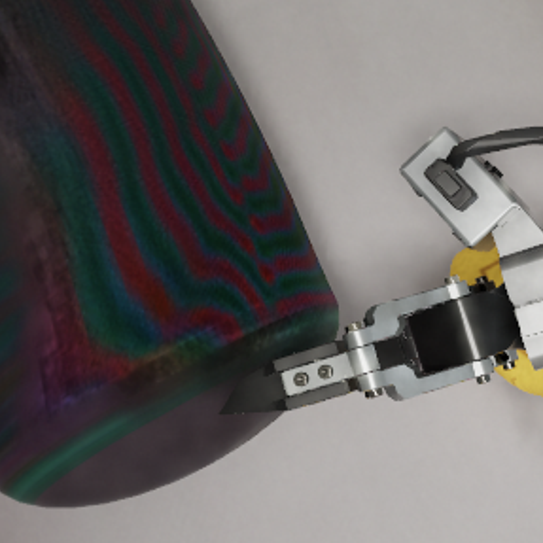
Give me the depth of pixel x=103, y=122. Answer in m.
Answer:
It's 0.499 m away.
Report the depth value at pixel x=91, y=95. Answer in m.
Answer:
Around 0.501 m.
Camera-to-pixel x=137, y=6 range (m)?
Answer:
Around 0.525 m.
